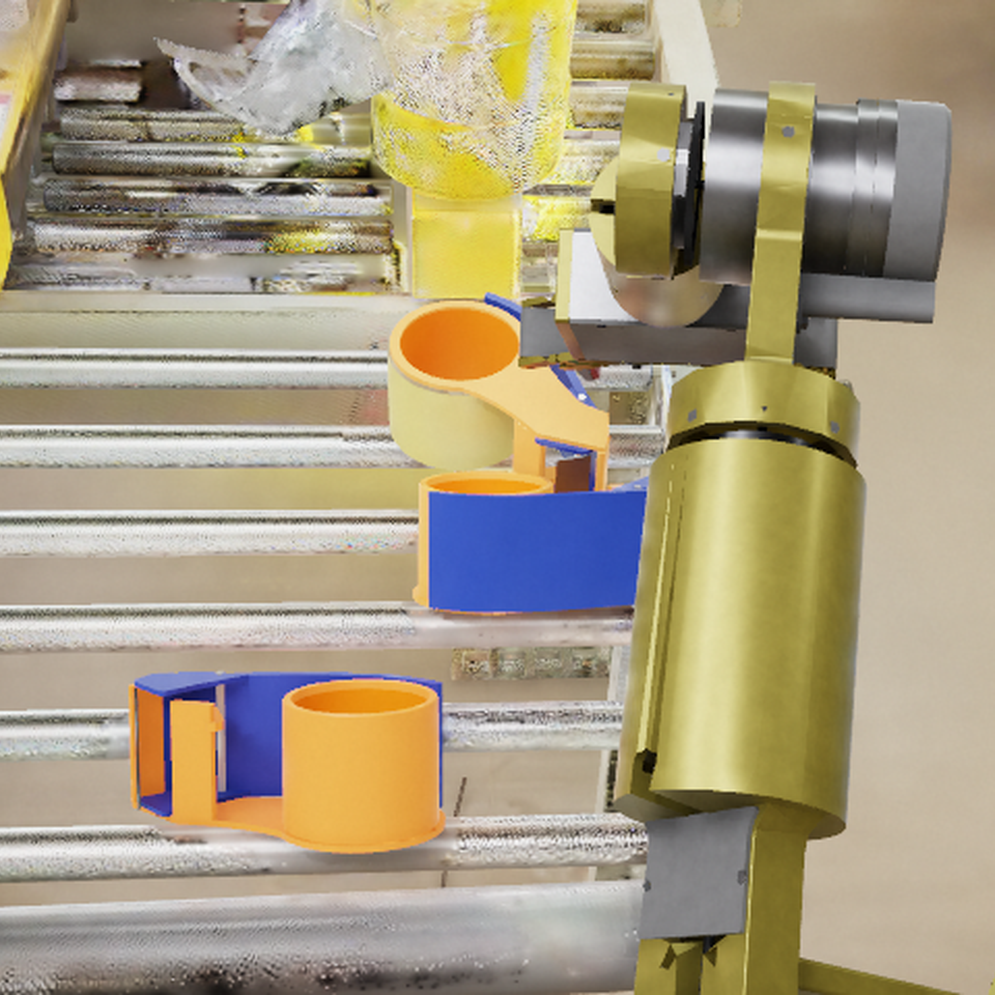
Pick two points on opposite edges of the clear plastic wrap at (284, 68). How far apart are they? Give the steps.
Actual size ≈ 11.0 cm
Edge pixels: (196, 93), (381, 42)
Size in the image = sqrt((381 - 196)^2 + (93 - 42)^2) = 192 px
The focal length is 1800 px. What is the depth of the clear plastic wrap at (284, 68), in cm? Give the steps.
Distance = focal length * actual size / size in the image = 1800 * 11.0 / 192 = 103.1 cm
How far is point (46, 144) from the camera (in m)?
1.46
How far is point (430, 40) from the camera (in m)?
1.03
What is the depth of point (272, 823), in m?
0.83
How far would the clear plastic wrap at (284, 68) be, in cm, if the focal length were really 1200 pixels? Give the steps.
Distance = focal length * actual size / size in the image = 1200 * 11.0 / 192 = 68.8 cm
